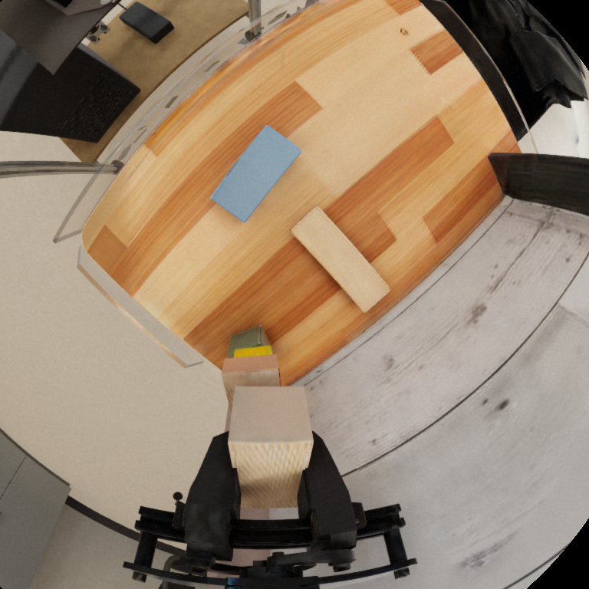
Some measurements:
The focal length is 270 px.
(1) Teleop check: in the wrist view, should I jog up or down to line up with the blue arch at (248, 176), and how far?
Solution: In the tool frame, the up-or-down offset from the tool line to the blue arch at (248, 176) is 11.3 centimetres up.
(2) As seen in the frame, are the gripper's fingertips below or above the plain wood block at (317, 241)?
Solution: In the frame, the gripper's fingertips are below the plain wood block at (317, 241).
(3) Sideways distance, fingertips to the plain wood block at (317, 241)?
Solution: Relative to the jaws, the side-to-side position of the plain wood block at (317, 241) is 3.8 centimetres to the right.
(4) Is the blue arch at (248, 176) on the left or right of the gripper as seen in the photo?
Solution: Relative to the end effector, the blue arch at (248, 176) falls on the left.
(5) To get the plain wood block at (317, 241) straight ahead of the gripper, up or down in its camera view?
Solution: In the camera picture, the vertical way to aim at the plain wood block at (317, 241) is up.
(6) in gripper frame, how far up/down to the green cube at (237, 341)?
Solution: The TCP, moving up or down in gripper coordinates to center on the green cube at (237, 341), needs to go 1.7 centimetres down.
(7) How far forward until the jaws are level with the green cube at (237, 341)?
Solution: Along where the gripper points, the separation between its tips and the green cube at (237, 341) is 11.6 centimetres.
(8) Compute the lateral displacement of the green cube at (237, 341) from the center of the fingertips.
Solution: The off-center distance of the green cube at (237, 341) from the gripper centerline is 2.5 centimetres to the left.
